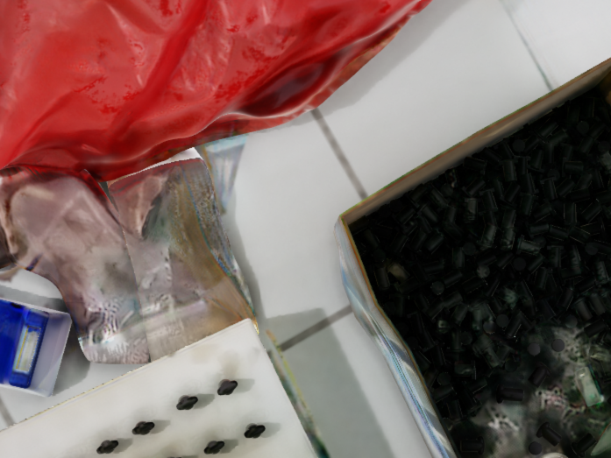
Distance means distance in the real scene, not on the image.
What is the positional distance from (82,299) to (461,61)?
1.111 feet

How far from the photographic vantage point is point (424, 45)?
1129 mm

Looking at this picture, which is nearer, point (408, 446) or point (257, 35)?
point (257, 35)

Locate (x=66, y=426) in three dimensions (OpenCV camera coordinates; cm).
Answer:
(-15.7, 13.0, 97.1)

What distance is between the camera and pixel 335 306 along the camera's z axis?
1099 mm

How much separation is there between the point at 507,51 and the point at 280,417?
348 mm

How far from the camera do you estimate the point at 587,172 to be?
110.6 cm

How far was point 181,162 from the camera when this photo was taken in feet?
3.514

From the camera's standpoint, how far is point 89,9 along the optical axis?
37.33 inches

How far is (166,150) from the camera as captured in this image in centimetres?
107.7

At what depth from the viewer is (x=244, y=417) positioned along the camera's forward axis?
0.982 meters

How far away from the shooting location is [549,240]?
3.584 ft

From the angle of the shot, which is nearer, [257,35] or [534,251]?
[257,35]

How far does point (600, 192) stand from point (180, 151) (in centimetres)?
31.3

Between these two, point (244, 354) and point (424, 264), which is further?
point (424, 264)

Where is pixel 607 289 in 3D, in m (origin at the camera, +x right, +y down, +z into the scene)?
(0.226, 0.045, 1.107)

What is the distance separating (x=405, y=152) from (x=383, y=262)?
0.089 m
